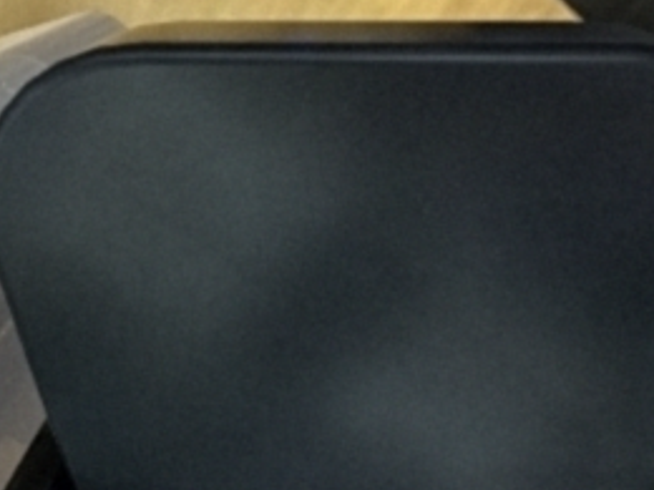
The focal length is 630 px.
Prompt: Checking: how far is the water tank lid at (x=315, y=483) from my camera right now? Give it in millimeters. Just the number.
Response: 74

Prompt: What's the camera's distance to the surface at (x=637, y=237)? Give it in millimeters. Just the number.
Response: 57

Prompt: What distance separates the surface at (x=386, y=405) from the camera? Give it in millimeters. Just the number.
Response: 68

